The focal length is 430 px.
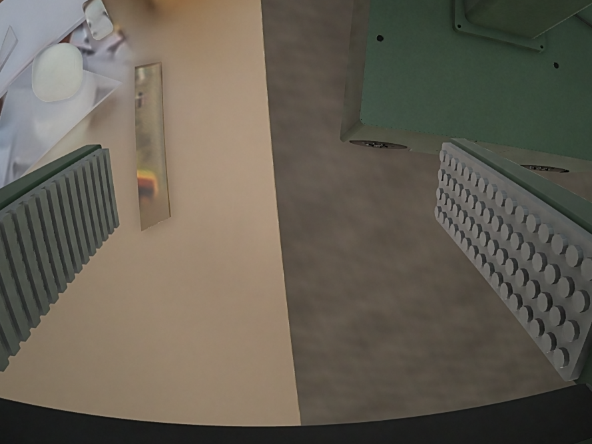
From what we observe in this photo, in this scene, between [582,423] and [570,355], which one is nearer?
[582,423]

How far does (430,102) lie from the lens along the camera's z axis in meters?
0.634

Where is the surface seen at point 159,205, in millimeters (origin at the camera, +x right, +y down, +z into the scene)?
(-88, -10, 266)

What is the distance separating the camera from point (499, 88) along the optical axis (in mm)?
634

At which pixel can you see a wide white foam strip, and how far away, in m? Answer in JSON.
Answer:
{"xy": [42, 14], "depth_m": 0.251}

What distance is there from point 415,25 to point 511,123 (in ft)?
0.756

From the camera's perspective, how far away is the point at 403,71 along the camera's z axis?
630mm

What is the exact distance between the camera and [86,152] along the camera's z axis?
0.097 metres

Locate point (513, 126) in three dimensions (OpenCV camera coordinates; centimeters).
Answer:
(36.5, -15.5, 63.9)

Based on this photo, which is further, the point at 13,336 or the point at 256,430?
the point at 13,336

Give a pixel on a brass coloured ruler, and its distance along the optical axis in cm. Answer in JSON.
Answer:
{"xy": [149, 74], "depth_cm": 25.9}

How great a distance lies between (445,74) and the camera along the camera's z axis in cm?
63.1

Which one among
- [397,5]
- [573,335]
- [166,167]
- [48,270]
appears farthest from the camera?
[397,5]

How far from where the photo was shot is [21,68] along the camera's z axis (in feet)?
0.835

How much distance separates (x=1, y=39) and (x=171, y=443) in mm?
349

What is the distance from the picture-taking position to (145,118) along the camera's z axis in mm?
262

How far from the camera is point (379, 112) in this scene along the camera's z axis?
0.635 metres

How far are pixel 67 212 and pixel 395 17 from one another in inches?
26.18

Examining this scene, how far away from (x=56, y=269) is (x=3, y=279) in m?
0.018
